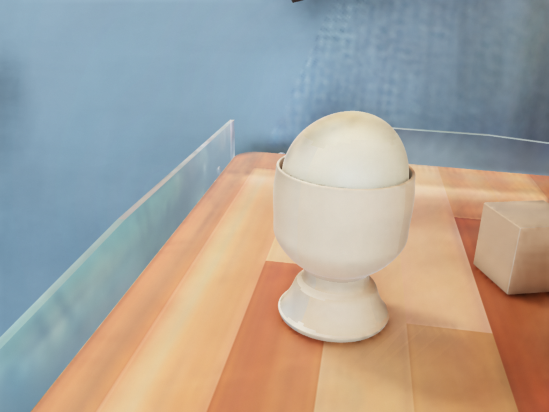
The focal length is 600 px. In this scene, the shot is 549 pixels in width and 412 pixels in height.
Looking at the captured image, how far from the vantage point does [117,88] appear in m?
0.499

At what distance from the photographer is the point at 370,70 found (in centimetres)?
46.3

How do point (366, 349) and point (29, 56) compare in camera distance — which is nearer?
point (366, 349)

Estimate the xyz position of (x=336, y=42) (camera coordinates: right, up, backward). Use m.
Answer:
(0.048, 0.127, -0.462)

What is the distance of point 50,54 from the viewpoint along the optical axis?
50.0cm

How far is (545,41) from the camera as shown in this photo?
43.9 centimetres

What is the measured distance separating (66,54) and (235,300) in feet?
1.150

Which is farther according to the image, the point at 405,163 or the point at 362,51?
the point at 362,51

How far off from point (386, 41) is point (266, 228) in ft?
0.748

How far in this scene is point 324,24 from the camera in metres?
0.460

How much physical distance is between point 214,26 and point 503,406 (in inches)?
14.80

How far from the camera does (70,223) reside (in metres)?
0.539

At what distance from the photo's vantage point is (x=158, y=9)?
0.477m

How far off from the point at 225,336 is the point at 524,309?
11.7 cm

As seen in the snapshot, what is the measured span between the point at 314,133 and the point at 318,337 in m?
0.070

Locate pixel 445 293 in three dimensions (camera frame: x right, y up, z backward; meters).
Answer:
(0.069, -0.036, -0.242)

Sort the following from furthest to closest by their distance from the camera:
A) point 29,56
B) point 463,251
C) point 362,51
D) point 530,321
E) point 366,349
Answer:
point 29,56
point 362,51
point 463,251
point 530,321
point 366,349

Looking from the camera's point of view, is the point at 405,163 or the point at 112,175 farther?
the point at 112,175

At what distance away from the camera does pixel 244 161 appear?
0.402m

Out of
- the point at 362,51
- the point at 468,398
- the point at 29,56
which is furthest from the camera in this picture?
the point at 29,56

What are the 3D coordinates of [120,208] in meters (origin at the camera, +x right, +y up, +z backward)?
(-0.136, -0.003, -0.527)

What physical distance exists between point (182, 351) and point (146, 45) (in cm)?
34.6

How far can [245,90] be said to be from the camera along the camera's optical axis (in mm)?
483
